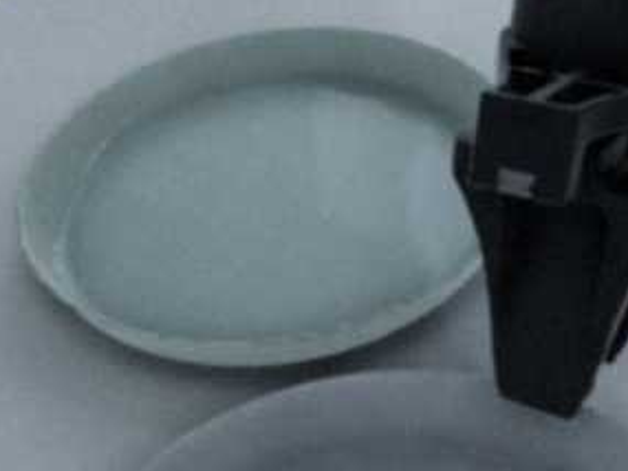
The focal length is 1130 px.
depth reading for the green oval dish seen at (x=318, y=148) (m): 0.444
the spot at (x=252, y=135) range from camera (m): 0.457
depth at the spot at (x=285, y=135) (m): 0.454
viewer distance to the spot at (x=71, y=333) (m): 0.387
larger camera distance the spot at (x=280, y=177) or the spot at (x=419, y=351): spot at (x=280, y=177)
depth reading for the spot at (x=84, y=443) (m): 0.348
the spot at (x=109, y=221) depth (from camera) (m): 0.426
